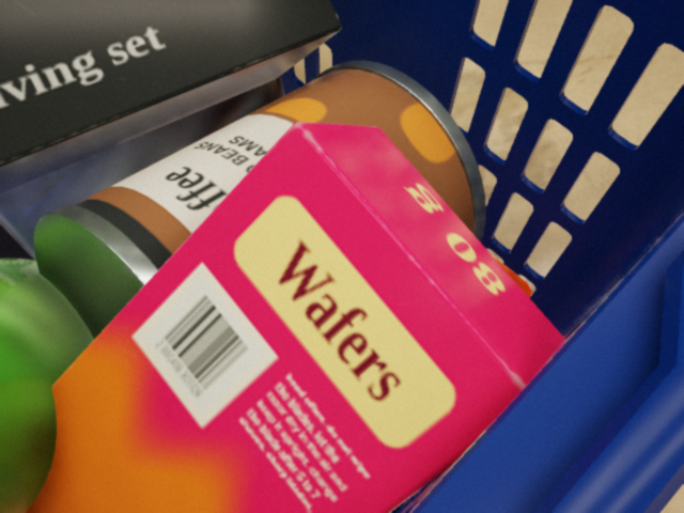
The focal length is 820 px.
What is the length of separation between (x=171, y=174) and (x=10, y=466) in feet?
0.241

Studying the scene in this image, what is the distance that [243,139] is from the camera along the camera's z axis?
0.206m

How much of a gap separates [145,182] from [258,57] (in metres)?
0.048

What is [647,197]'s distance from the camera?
0.224m

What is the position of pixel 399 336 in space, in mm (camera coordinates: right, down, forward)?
(10, 14, 148)

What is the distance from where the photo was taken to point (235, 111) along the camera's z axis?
297mm

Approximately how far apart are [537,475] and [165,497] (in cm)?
8.3

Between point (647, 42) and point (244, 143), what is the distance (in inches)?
3.88

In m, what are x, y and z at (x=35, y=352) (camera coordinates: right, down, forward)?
(-0.067, 0.021, 0.181)

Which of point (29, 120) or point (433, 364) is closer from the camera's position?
point (433, 364)

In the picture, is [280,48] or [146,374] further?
[280,48]

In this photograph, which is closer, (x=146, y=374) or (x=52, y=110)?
(x=146, y=374)

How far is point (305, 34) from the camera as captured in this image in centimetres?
22.2

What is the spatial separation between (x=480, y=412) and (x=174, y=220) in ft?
0.265

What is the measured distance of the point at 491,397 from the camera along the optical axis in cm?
14.2

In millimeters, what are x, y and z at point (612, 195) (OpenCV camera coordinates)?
(77, -18, 234)

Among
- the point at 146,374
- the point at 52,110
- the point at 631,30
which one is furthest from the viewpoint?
the point at 631,30

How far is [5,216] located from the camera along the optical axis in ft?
0.816

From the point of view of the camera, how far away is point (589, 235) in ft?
0.836

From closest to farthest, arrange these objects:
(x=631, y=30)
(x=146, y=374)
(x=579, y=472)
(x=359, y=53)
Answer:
(x=579, y=472) → (x=146, y=374) → (x=359, y=53) → (x=631, y=30)

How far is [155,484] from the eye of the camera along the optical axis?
0.173m

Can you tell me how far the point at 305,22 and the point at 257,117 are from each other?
0.029m

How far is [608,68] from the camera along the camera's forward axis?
40.5 centimetres
